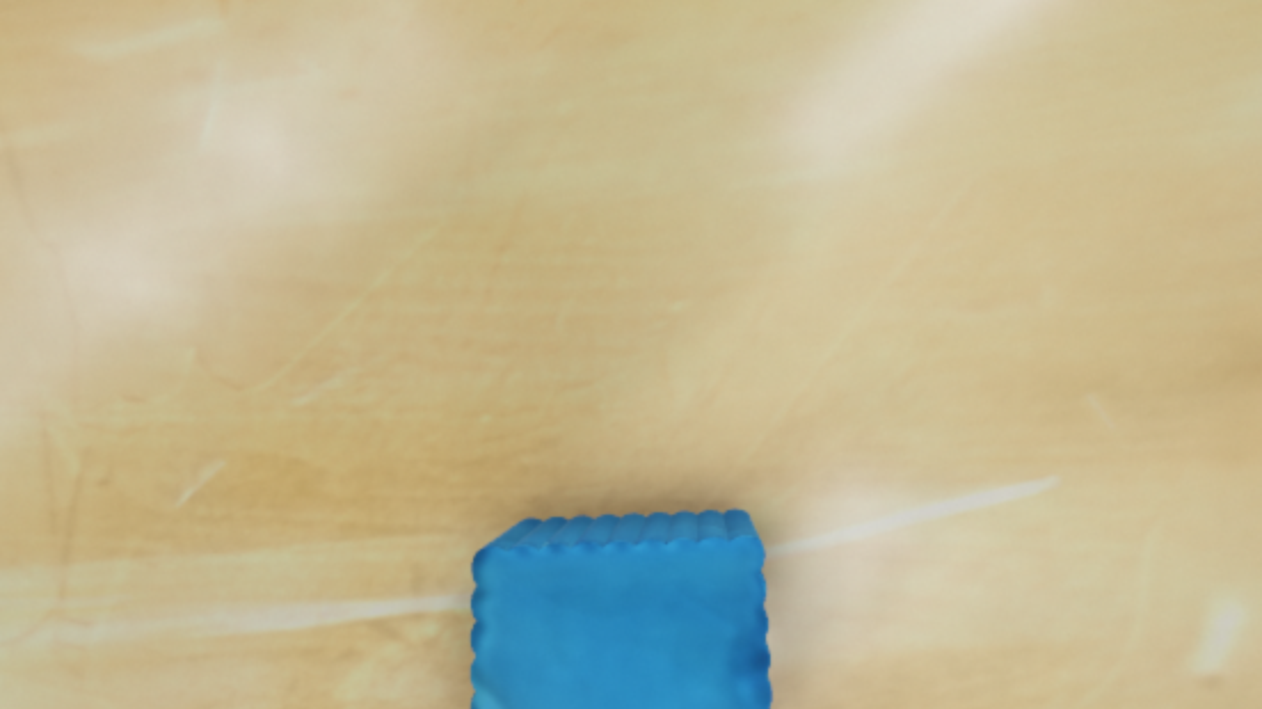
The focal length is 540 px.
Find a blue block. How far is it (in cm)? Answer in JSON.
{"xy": [586, 655], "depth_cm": 11.4}
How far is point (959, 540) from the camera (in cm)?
14.5
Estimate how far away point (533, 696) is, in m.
0.11
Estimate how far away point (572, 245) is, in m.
0.15
